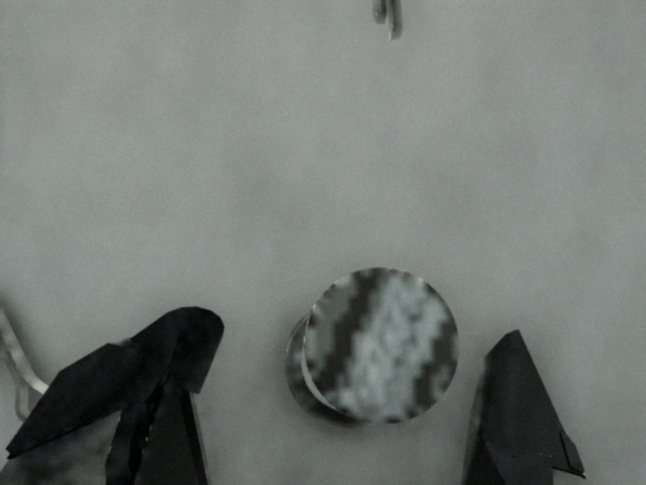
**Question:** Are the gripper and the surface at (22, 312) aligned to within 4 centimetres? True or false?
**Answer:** False.

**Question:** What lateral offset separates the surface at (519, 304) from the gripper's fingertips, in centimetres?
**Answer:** 3.8 centimetres right.

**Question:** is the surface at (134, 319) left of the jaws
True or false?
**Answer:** True.

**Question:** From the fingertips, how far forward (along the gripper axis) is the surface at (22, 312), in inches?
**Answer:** Approx. 0.9 inches.

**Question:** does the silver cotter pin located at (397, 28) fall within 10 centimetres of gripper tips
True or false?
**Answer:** True.

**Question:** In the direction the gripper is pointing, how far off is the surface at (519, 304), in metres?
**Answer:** Approx. 0.026 metres.

